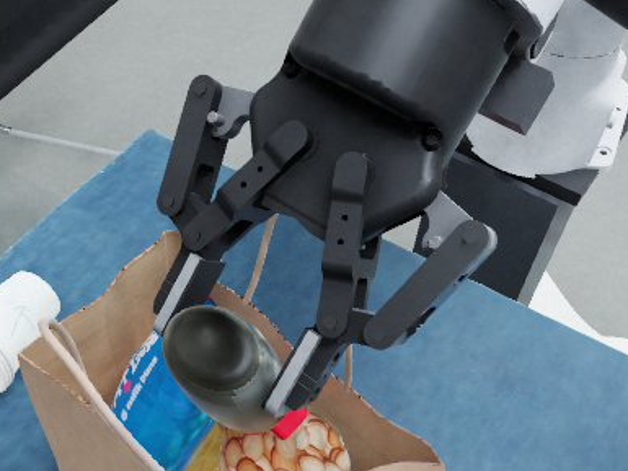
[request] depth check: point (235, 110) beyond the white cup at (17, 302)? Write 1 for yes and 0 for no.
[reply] 0
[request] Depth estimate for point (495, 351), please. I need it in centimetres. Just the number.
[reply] 72.8
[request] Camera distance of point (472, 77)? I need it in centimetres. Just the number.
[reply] 28.6
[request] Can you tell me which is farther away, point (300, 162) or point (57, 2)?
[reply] point (57, 2)
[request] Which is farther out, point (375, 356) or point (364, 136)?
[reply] point (375, 356)
